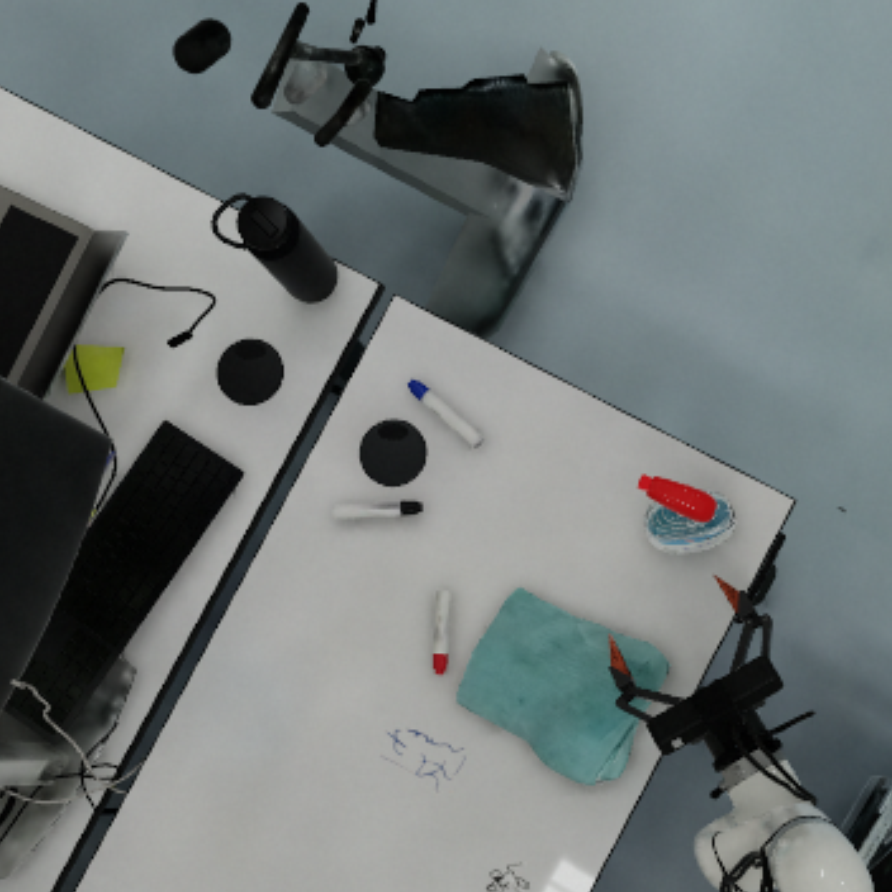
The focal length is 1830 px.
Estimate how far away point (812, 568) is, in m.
3.179
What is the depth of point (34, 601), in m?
2.185
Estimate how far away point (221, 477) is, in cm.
241.2
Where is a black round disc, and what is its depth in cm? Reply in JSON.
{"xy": [244, 371], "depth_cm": 244.0}
